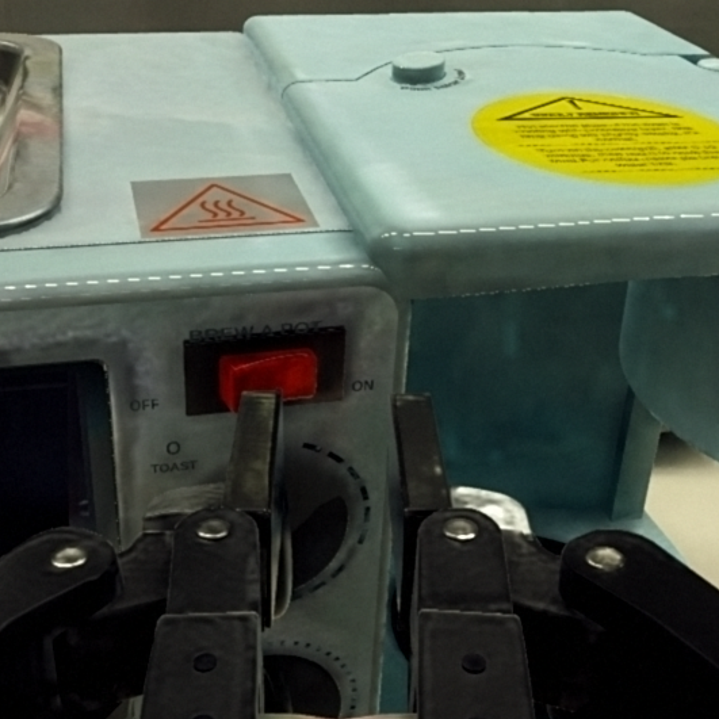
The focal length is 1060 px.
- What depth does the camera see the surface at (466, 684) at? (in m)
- 0.113 meters
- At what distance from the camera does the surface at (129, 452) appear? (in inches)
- 8.0 inches
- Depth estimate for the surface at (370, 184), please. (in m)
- 0.215 meters
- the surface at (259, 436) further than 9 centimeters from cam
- Yes
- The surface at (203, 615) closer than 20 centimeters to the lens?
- Yes
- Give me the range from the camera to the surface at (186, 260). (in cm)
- 19.4 centimeters
